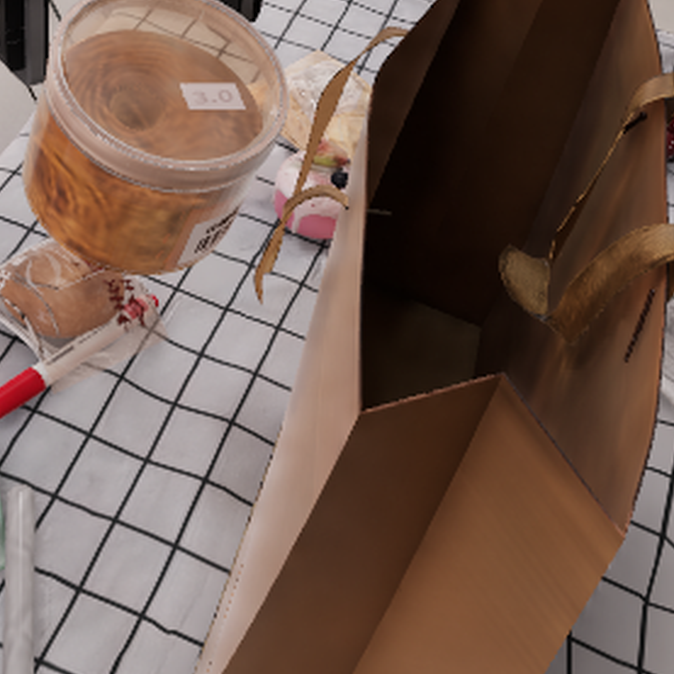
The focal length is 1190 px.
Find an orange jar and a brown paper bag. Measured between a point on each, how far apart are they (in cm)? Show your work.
Orange jar: at (137, 88), depth: about 39.9 cm
Brown paper bag: at (470, 439), depth: about 42.1 cm
Difference in the image plane: about 16.8 cm
Depth difference = 42.1 - 39.9 = 2.2 cm
Distance = sqrt(difference in the image plane^2 + depth difference^2) = sqrt(16.8^2 + 2.2^2) = 16.9 cm
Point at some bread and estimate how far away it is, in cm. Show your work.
Pixel: (105, 327)
Edges: (26, 248), (92, 376)
Span in the image = sqrt((92 - 26)^2 + (376 - 248)^2) = 144 px
Actual span: about 9.5 cm
Distance from the camera = focal length * actual span / span in the image = 1190 * 9.5 / 144 = 78.5 cm
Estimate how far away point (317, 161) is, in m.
0.867
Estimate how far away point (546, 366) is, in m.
0.608
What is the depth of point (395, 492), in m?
0.426
